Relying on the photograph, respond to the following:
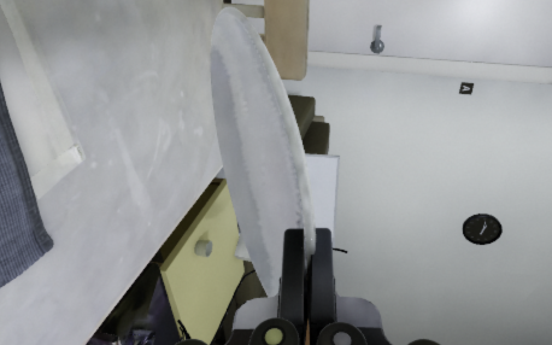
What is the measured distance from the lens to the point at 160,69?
1.887 ft

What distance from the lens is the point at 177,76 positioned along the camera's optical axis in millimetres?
621

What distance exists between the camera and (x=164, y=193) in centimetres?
63.1

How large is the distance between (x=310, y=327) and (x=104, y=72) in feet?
1.488

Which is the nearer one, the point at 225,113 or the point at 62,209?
the point at 225,113

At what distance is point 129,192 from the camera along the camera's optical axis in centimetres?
54.5

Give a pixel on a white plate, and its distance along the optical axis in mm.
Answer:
(263,175), 197 mm

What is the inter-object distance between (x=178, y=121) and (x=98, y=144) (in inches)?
7.22

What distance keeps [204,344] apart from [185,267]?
137.2cm

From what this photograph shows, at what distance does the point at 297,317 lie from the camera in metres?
0.100

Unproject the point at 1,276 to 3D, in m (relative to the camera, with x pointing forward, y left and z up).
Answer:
(0.380, 0.255, -0.097)

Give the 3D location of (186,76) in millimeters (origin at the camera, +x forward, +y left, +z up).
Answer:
(646, 149, 161)

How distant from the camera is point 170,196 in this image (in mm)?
650

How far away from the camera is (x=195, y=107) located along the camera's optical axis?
692 mm

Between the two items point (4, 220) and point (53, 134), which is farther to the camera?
point (53, 134)

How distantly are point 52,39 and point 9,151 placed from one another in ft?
0.390

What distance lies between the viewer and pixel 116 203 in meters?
0.522

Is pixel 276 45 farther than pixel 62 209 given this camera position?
Yes
